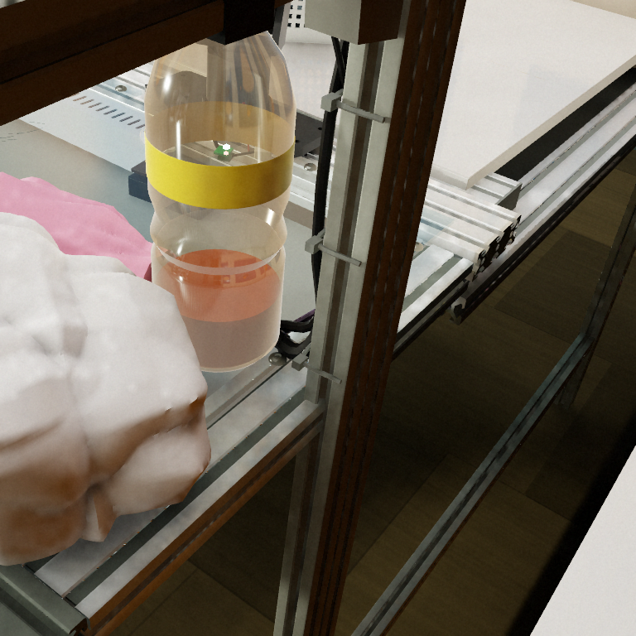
Out of the point at (421, 472) and the point at (20, 327), closest to the camera is the point at (20, 327).
From where the picture was taken, the point at (423, 446) is about 1.59 meters away.
The estimated distance from the point at (327, 237) to the point at (430, 633) is 0.99 meters.
The real-world distance between the point at (489, 411) and the point at (590, 417) is approximately 0.21 meters.
The camera is separated from the point at (590, 417) by 1.70 meters.
Comparing how far the point at (327, 237) and the point at (489, 411) are from the camera, the nearer is the point at (327, 237).
